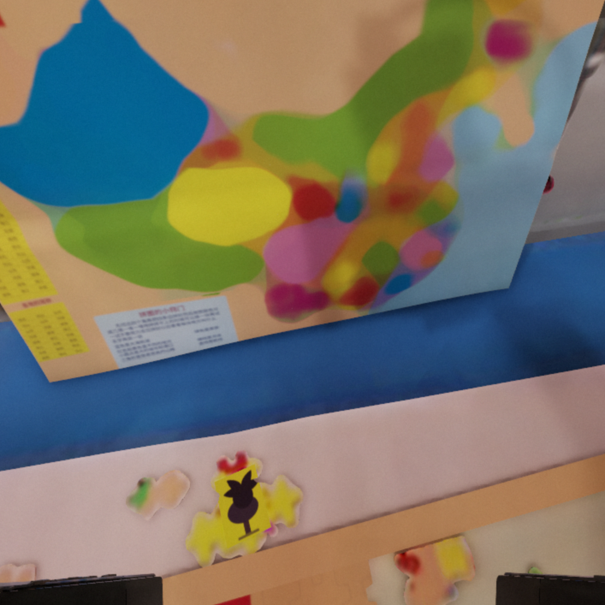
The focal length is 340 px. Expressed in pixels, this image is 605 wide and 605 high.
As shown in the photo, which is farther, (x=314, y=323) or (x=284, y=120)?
(x=314, y=323)

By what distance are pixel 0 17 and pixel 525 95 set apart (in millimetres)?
284

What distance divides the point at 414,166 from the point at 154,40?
166 mm

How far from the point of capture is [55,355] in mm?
276

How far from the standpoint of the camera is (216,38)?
0.167 meters

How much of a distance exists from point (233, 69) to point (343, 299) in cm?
17.6

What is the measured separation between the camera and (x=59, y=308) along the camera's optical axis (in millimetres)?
255

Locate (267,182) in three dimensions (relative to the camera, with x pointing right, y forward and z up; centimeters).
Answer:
(-2.1, 21.7, 8.0)

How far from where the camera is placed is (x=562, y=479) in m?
0.222

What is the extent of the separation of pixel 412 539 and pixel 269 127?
0.864 ft

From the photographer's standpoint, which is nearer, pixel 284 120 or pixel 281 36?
pixel 281 36

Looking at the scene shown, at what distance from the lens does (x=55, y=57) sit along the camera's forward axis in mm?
165

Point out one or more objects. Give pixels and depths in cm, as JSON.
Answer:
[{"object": "map reference poster", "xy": [24, 62], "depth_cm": 16.5}]

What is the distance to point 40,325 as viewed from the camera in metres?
0.261

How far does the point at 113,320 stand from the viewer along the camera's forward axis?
264 mm

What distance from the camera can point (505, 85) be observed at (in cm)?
19.3

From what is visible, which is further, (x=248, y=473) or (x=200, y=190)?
(x=248, y=473)

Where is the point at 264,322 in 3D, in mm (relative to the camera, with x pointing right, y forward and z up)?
(-29, 282, -14)
